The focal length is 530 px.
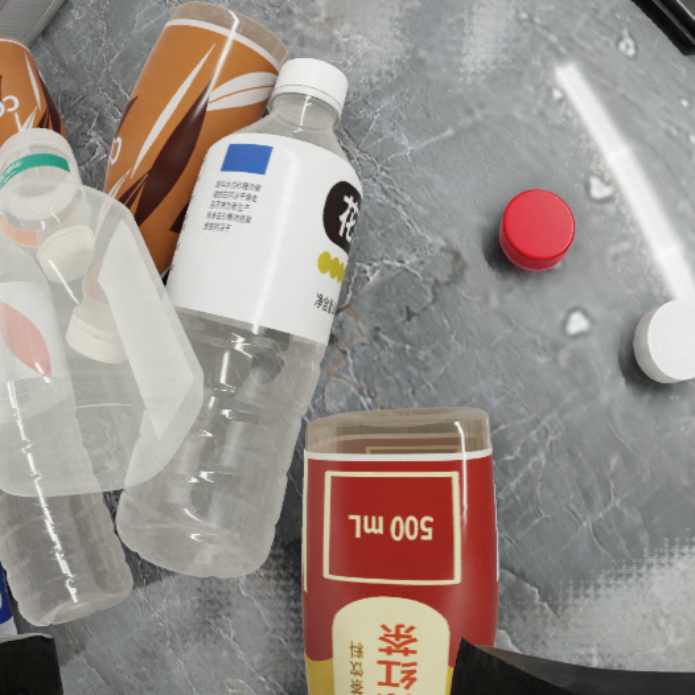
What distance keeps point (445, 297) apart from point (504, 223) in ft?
0.127

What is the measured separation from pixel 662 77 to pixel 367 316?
188 millimetres

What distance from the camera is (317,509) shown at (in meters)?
0.146

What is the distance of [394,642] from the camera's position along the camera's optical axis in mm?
135

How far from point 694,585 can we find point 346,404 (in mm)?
173

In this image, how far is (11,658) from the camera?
2.29 inches

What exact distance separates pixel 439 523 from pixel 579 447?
0.292 ft

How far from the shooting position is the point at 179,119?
0.186 m

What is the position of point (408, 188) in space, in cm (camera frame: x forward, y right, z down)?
(22.2, 2.8, -6.9)

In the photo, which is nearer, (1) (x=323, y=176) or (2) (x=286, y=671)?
(1) (x=323, y=176)

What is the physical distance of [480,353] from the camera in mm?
208

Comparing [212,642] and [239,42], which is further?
[212,642]

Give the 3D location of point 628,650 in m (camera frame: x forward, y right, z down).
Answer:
(0.178, 0.122, 0.128)

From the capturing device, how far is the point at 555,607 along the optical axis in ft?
0.616

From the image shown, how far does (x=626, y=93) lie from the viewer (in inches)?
8.07

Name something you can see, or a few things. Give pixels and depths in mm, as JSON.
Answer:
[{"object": "clear plastic bottle", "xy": [243, 325], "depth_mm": 164}]

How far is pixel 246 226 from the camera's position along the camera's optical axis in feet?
0.545

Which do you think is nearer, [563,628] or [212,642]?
[563,628]
